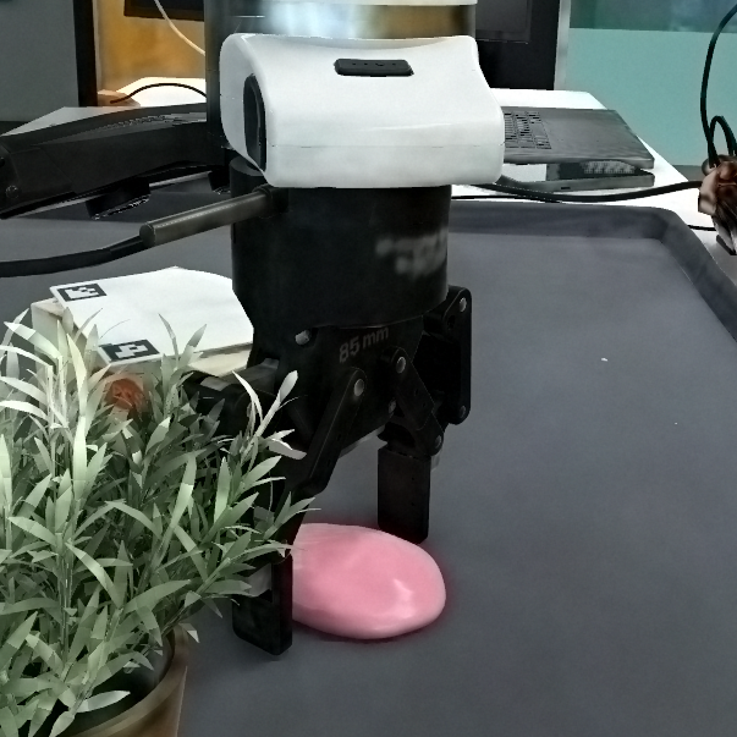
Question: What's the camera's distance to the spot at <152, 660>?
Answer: approximately 26.5 centimetres

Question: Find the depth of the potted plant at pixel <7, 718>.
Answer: approximately 23.0 centimetres

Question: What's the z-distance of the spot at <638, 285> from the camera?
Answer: approximately 77.2 centimetres

